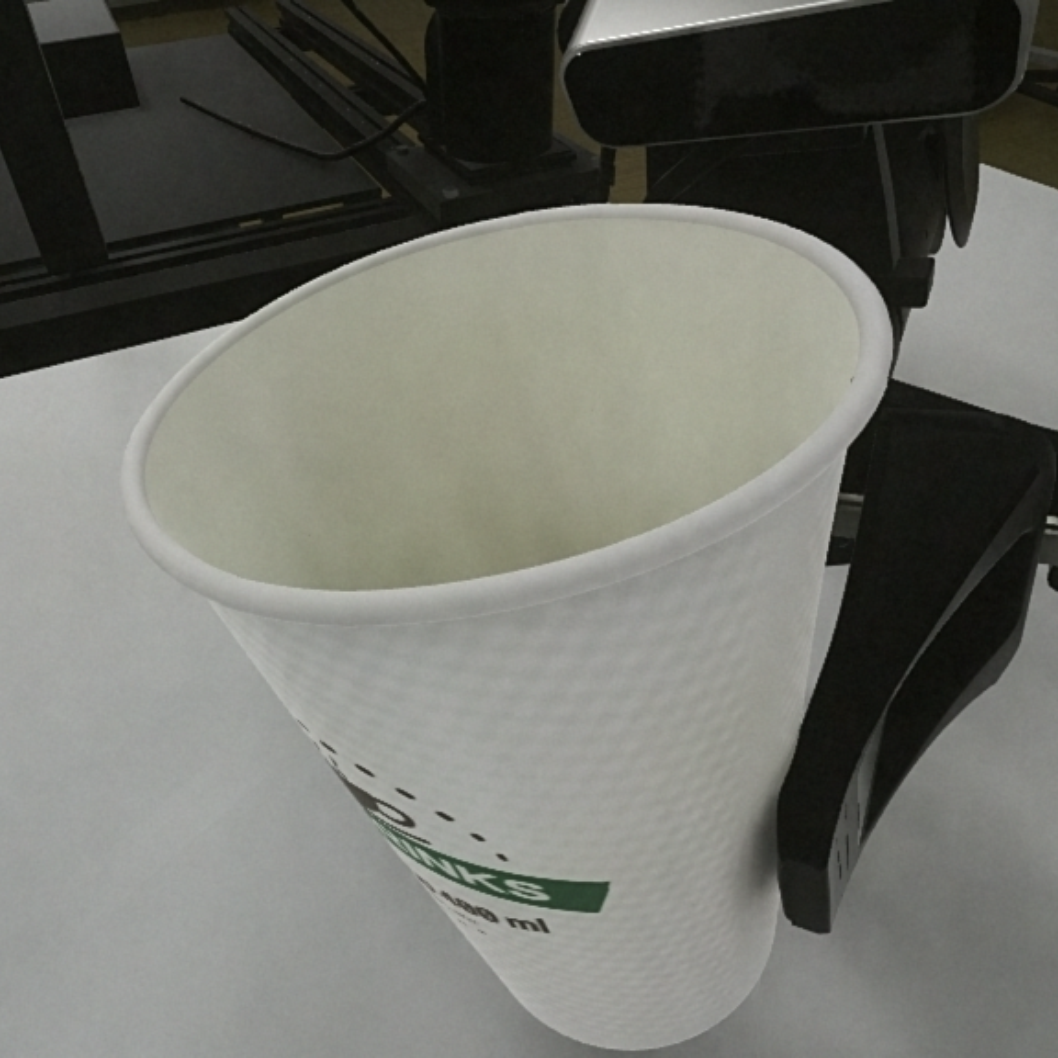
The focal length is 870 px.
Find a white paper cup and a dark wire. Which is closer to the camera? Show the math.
White paper cup: pixel (566, 652), depth ~ 7.4 cm
Dark wire: pixel (241, 127), depth ~ 80.8 cm
Compare the depths: 7.4 < 80.8
Closer to the camera: white paper cup
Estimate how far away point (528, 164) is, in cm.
55.9
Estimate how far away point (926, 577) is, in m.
0.125
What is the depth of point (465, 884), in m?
0.112
